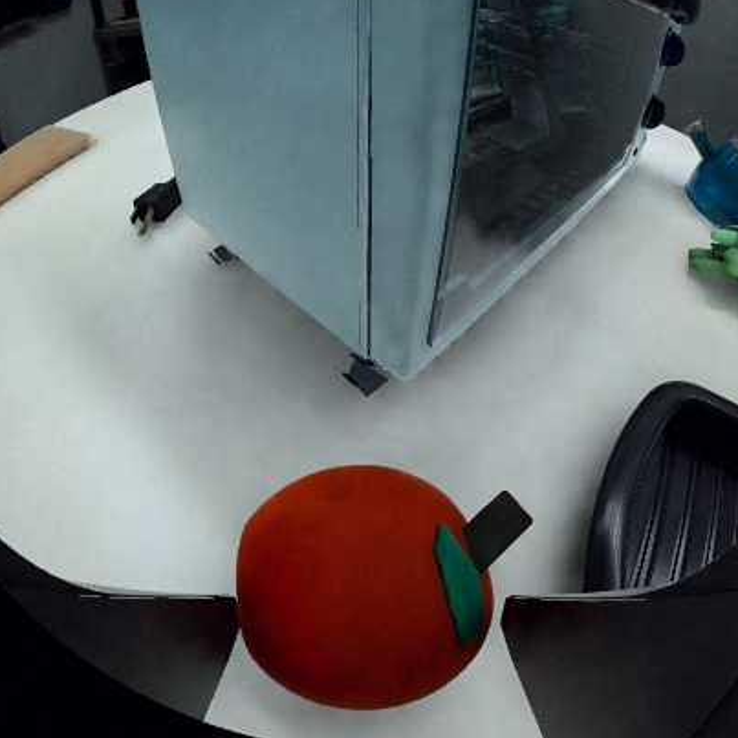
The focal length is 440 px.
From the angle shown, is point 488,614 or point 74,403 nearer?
point 488,614

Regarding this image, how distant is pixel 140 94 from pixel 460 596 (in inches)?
29.62

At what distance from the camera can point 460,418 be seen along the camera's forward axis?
0.652 ft

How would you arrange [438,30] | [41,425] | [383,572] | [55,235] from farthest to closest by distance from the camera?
1. [55,235]
2. [41,425]
3. [383,572]
4. [438,30]

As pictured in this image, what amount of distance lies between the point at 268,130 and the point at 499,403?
0.510 ft

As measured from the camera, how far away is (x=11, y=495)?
166 millimetres

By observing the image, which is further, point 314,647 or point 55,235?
point 55,235

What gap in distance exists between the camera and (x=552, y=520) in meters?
0.167

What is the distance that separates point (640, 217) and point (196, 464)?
37.2 cm

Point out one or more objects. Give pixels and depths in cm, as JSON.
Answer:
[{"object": "kettle", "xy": [724, 185], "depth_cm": 28.2}, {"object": "light blue toaster oven", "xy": [504, 28], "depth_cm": 7.8}, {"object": "brown board", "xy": [28, 162], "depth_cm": 38.0}, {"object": "red toy tomato", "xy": [387, 614], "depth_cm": 8.9}]

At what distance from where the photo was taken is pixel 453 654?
95mm

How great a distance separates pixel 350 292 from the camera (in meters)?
0.156

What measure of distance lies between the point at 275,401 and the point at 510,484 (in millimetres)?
113

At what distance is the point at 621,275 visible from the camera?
25.9cm

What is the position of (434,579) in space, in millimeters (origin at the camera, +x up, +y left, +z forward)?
(-51, -16, 96)

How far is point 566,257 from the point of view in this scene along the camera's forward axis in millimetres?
269

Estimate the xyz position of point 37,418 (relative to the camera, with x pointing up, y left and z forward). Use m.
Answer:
(-0.032, 0.183, 0.193)

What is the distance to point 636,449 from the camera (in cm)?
15.2
